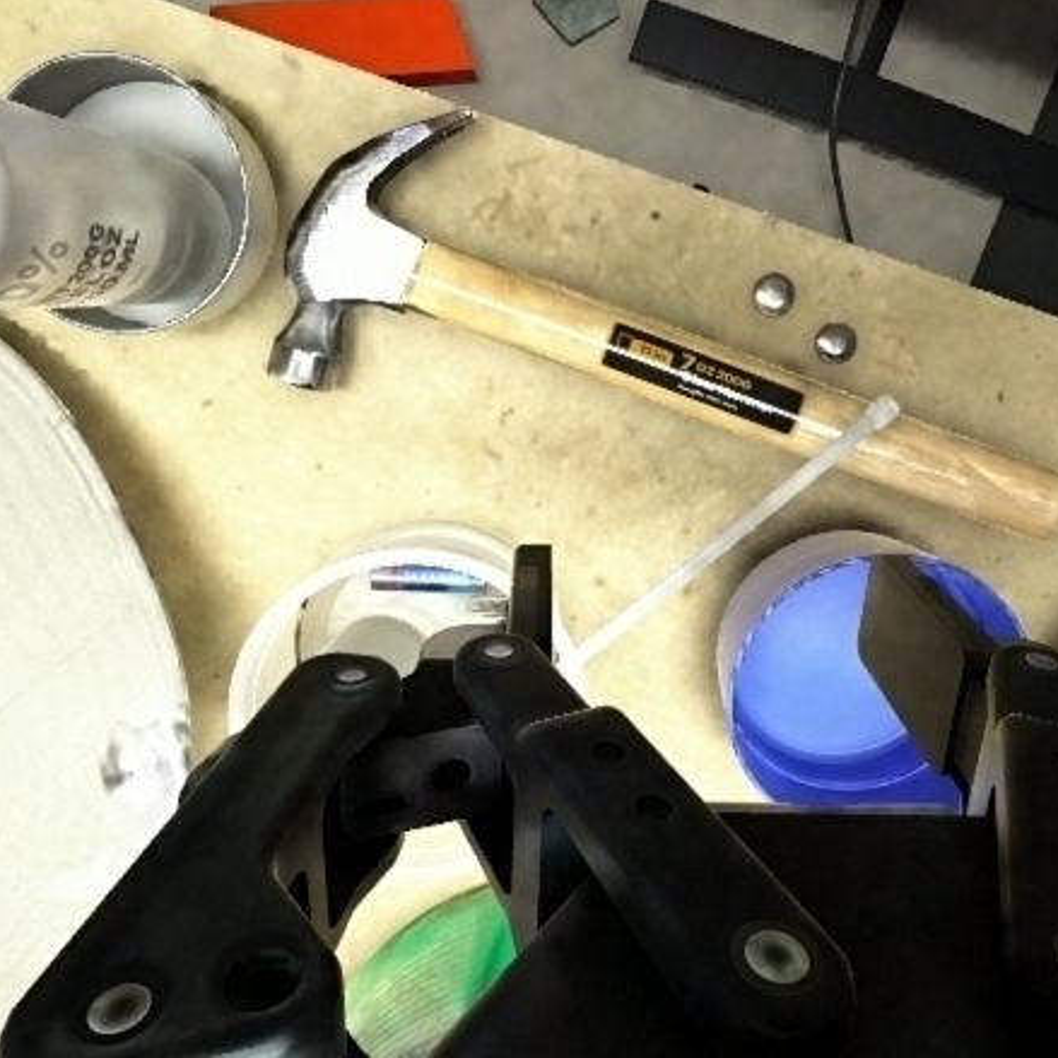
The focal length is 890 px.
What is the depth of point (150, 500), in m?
0.34
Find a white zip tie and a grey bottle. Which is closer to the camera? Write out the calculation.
White zip tie: at (880, 410), depth ≈ 27.5 cm
Grey bottle: at (90, 239), depth ≈ 22.1 cm
Comparison: 22.1 < 27.5
Answer: grey bottle
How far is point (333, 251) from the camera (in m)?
0.30
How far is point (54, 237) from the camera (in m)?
0.20
